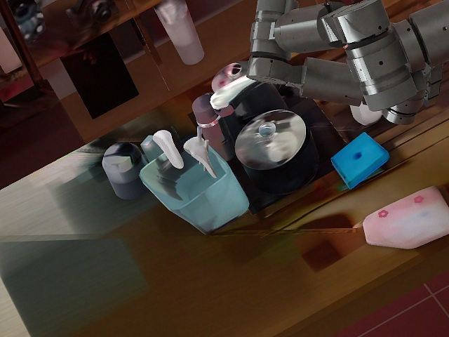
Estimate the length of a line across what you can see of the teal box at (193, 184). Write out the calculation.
Physical span: about 23.5 cm
Edge pixels: (155, 132), (224, 226)
Span in pixels = sqrt((224 - 155)^2 + (226 - 132)^2) = 117 px
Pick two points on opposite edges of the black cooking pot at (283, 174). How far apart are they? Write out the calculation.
Physical span: about 15.2 cm
Edge pixels: (256, 187), (314, 143)
Span in pixels = sqrt((314 - 256)^2 + (187 - 143)^2) = 73 px
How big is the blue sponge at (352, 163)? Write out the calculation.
Physical span: about 10.2 cm
Edge pixels: (339, 175), (378, 143)
Span in pixels = sqrt((378 - 339)^2 + (175 - 143)^2) = 50 px
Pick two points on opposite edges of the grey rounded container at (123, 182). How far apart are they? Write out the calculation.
Physical span: about 12.3 cm
Edge pixels: (115, 143), (140, 196)
Span in pixels = sqrt((140 - 115)^2 + (196 - 143)^2) = 59 px
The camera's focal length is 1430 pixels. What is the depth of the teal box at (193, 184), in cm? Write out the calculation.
Distance from the camera = focal length * physical span / span in pixels = 1430 * 23.5 / 117 = 287.2 cm
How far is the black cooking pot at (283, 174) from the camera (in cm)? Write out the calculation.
Distance from the camera = focal length * physical span / span in pixels = 1430 * 15.2 / 73 = 297.8 cm
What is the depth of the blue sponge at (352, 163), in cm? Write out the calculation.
Distance from the camera = focal length * physical span / span in pixels = 1430 * 10.2 / 50 = 291.7 cm
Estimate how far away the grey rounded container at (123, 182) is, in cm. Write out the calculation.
Distance from the camera = focal length * physical span / span in pixels = 1430 * 12.3 / 59 = 298.1 cm
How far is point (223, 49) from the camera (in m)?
4.329
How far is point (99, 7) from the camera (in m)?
3.990
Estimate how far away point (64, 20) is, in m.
4.110
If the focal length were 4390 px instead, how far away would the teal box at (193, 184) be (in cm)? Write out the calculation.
Distance from the camera = focal length * physical span / span in pixels = 4390 * 23.5 / 117 = 881.8 cm
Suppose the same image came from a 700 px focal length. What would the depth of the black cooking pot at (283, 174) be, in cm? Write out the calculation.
Distance from the camera = focal length * physical span / span in pixels = 700 * 15.2 / 73 = 145.8 cm
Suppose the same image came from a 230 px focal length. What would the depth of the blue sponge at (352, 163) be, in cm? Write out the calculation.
Distance from the camera = focal length * physical span / span in pixels = 230 * 10.2 / 50 = 46.9 cm
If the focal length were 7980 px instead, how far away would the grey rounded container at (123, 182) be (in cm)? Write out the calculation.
Distance from the camera = focal length * physical span / span in pixels = 7980 * 12.3 / 59 = 1663.6 cm
